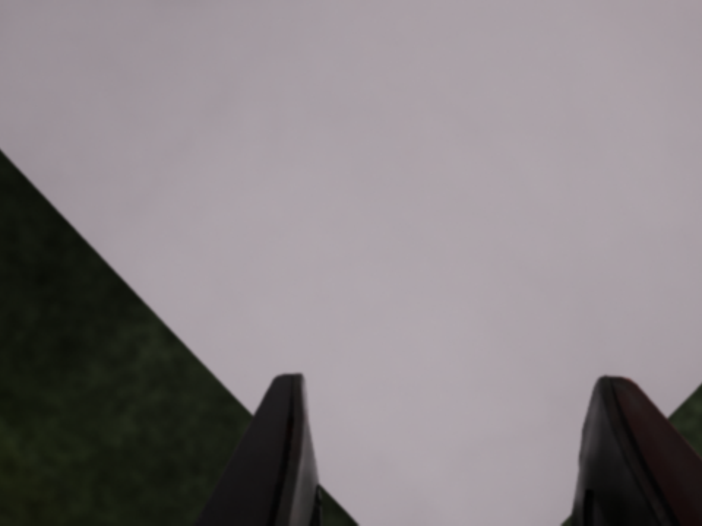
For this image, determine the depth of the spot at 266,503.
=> The camera is 7.8 cm from the spot at 266,503.
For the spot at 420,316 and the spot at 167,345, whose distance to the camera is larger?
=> That would be the spot at 167,345.
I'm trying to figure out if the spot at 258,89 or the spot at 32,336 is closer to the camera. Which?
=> I'd say the spot at 258,89.
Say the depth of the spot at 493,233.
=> Around 35.9 cm.
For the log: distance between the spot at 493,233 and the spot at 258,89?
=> Estimated: 11.0 cm.
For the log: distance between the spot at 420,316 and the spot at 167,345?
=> 60.0 cm
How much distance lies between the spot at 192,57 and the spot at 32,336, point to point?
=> It's about 63.2 cm.
